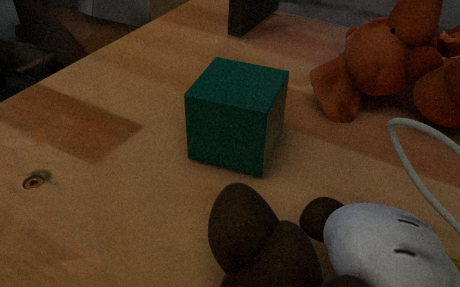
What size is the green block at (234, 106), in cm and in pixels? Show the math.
Real size ≈ 4.0 cm
Opposite edges: (222, 167), (243, 62)
Size in the image = √((243 - 222)² + (167 - 62)²) = 107 px
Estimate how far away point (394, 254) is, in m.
0.081
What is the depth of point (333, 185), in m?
0.151
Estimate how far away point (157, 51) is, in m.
0.228
